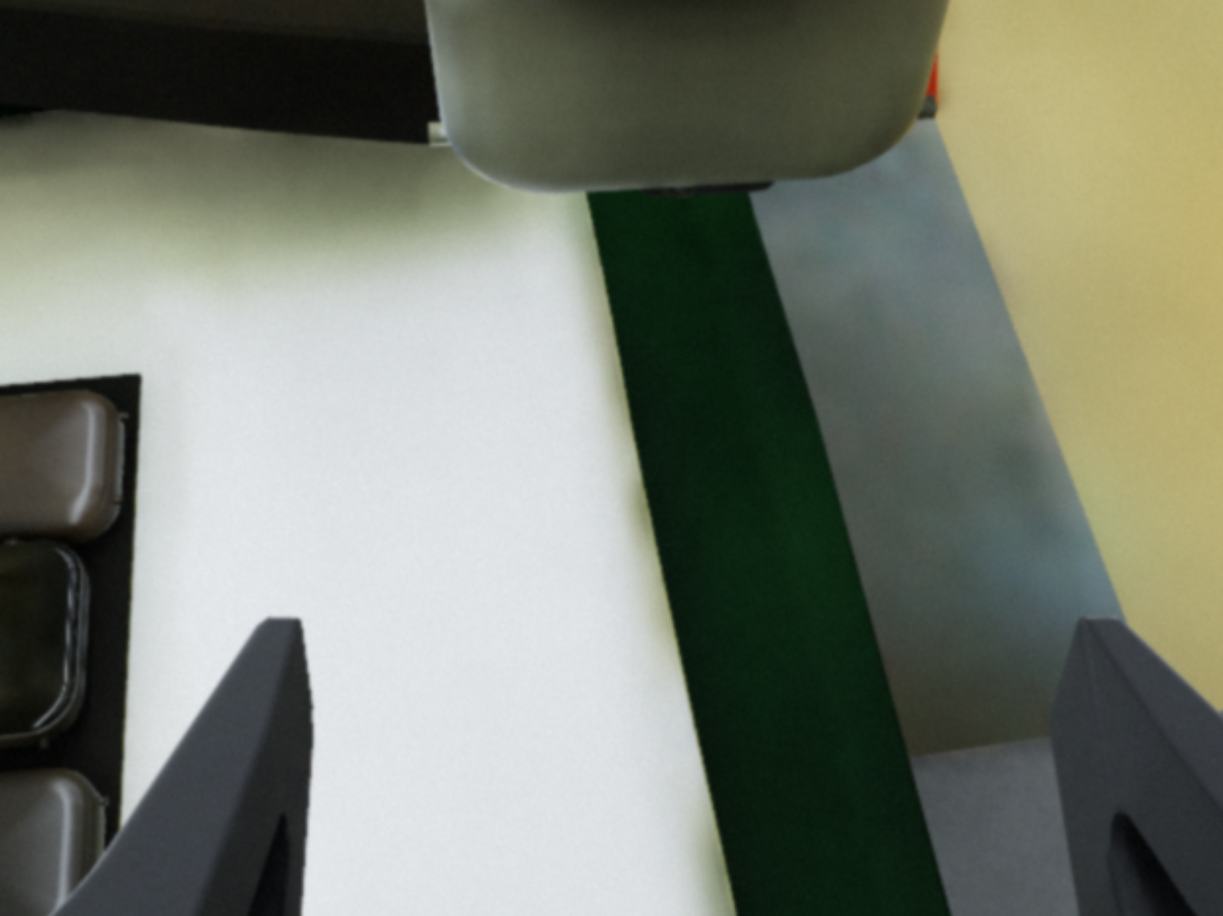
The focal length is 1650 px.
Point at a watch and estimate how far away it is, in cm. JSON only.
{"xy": [536, 85], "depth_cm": 15.4}
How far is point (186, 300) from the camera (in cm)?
45.3
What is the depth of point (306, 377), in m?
0.438
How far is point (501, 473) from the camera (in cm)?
41.9
